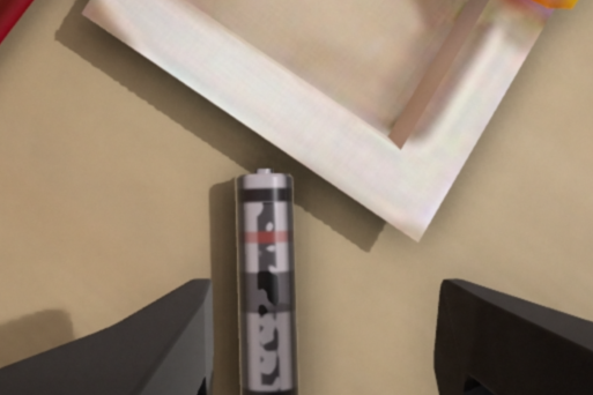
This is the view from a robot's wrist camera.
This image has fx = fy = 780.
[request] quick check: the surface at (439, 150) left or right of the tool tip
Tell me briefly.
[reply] The surface at (439, 150) is positioned to the gripper's right.
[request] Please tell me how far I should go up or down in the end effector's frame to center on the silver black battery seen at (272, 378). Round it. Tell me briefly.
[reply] Move the gripper 2 centimeters down.
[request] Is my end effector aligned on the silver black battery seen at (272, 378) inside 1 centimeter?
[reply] No.
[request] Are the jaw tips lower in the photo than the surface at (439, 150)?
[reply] Yes.
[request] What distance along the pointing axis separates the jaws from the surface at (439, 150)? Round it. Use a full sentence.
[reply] The along-axis distance from the fingertips to the surface at (439, 150) works out to 3 centimeters.
